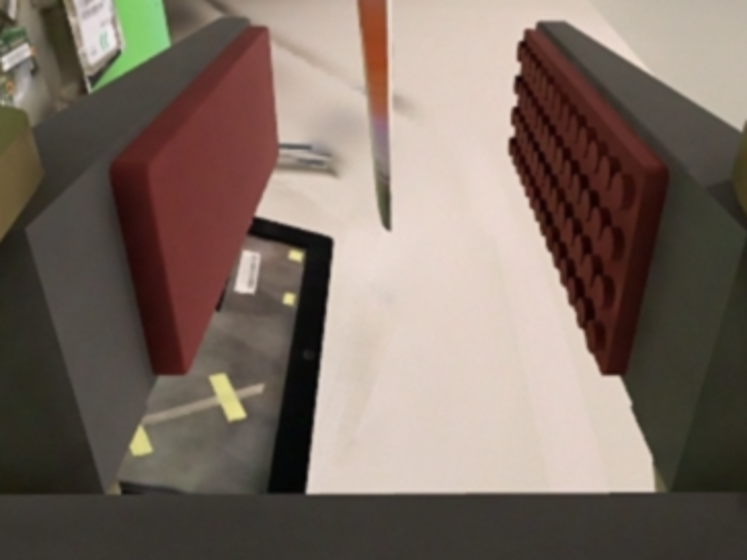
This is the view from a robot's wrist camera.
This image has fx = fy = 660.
With the gripper as reference, the point at <226, 306> sits to the left.
Of the point at <325, 243> and the point at <224, 405>, the one closer to the gripper's fingertips is the point at <224, 405>.
The point at <226, 306> is at a depth of 0.434m.
In the eye-in-hand camera, the up/down gap between the gripper's aim and the point at <226, 306> is 0.219m down.
